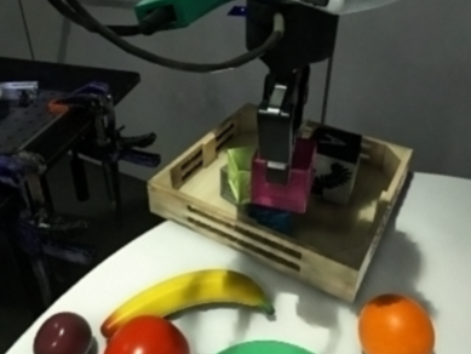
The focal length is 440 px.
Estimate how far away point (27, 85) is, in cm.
79.1
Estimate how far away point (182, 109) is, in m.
1.594
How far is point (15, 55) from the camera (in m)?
1.880
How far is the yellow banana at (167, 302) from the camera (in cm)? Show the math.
True size ≈ 15.8 cm
Edges: (115, 310), (261, 288)
Size in pixels = √((261 - 115)² + (310 - 288)²) = 148 px
Depth = focal length × true size / size in pixels = 440 × 15.8 / 148 = 47.0 cm
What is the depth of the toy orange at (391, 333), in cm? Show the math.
True size ≈ 7.0 cm
Edges: (358, 333), (434, 333)
Size in pixels = 434 - 358 = 76 px
Depth = focal length × true size / size in pixels = 440 × 7.0 / 76 = 40.5 cm
